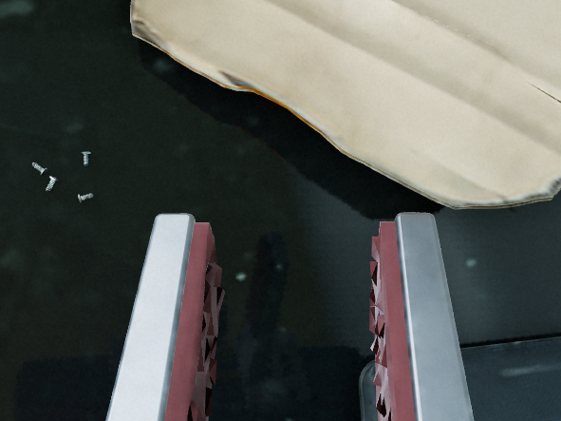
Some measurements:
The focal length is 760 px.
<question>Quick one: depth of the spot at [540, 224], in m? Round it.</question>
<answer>0.20 meters</answer>
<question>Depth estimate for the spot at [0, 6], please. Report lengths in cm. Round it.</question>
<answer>19 centimeters</answer>
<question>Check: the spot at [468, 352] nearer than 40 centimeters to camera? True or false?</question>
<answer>true</answer>
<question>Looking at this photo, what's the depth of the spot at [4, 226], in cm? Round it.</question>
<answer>19 centimeters</answer>
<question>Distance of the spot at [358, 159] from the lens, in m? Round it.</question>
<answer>0.16 meters</answer>
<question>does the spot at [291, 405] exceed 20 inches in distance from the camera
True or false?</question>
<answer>false</answer>
